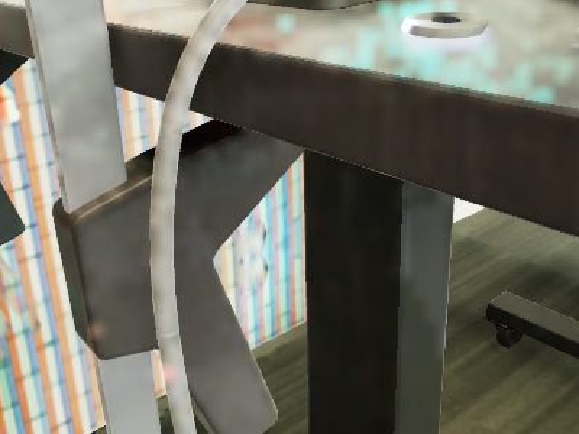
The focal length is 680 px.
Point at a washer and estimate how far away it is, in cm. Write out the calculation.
Pixel: (463, 26)
Endpoints: (402, 25), (487, 25)
Apparent size = 487 − 402 = 85 px
Physical size ≈ 1.7 cm
Depth = focal length × physical size / apparent size = 680 × 1.7 / 85 = 13.6 cm
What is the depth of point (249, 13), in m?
0.184
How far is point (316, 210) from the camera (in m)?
0.497
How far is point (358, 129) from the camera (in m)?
0.124
